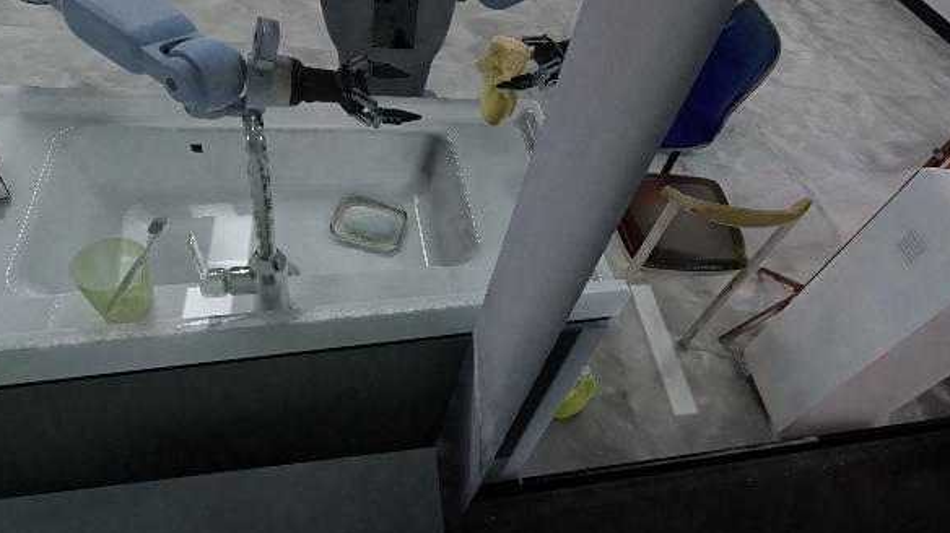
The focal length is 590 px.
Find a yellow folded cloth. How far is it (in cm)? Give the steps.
Pixel: (501, 59)
Edge pixels: (486, 120), (508, 37)
Span in the image = √((508 − 486)² + (120 − 37)²) = 86 px
Real span ≈ 14.3 cm
Depth = focal length × real span ÷ span in the image = 590 × 14.3 ÷ 86 = 98.1 cm
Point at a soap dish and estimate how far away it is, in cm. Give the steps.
Pixel: (397, 215)
Edge pixels: (335, 213), (403, 232)
Span in the image = √((403 − 335)² + (232 − 213)²) = 71 px
Real span ≈ 13.0 cm
Depth = focal length × real span ÷ span in the image = 590 × 13.0 ÷ 71 = 108.0 cm
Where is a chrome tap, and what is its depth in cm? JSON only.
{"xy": [264, 267], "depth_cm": 70.8}
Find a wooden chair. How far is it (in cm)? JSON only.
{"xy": [656, 226], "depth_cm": 141.3}
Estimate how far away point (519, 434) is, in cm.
123.3
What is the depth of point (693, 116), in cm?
196.0
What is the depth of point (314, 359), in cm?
82.0
